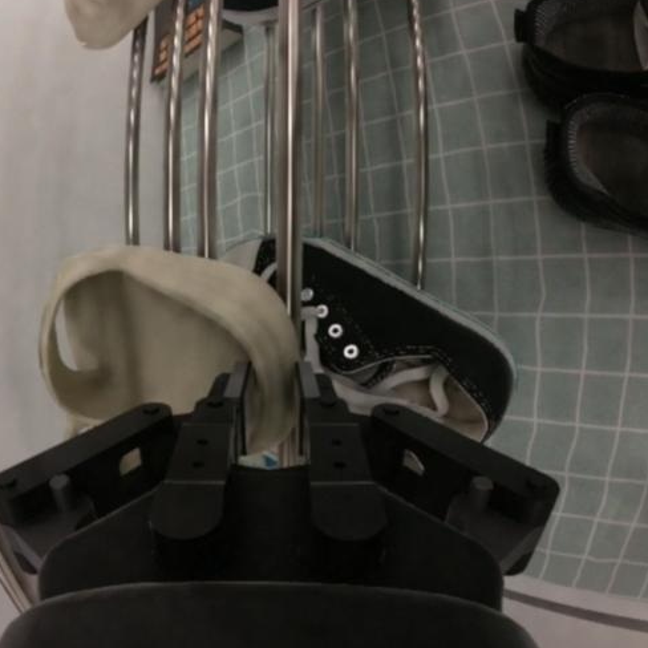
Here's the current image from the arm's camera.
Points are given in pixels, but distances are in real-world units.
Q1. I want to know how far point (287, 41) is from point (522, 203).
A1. Going straight from point (287, 41) to point (522, 203) covers 0.23 meters.

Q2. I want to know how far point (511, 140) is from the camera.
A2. Along the camera's viewing axis, point (511, 140) is 0.28 meters out.

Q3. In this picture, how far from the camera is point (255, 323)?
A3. In this image, the depth of point (255, 323) is roughly 0.14 meters.

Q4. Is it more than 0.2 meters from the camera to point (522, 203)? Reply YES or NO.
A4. YES

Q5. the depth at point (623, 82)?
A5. Point (623, 82) sits 0.17 meters from the camera.

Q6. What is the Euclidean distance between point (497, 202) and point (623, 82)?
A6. distance from point (497, 202) to point (623, 82) is roughly 0.15 meters

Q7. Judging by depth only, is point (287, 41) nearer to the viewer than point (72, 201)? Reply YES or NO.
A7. YES

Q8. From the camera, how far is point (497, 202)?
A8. The camera's distance to point (497, 202) comes out to 0.30 meters.

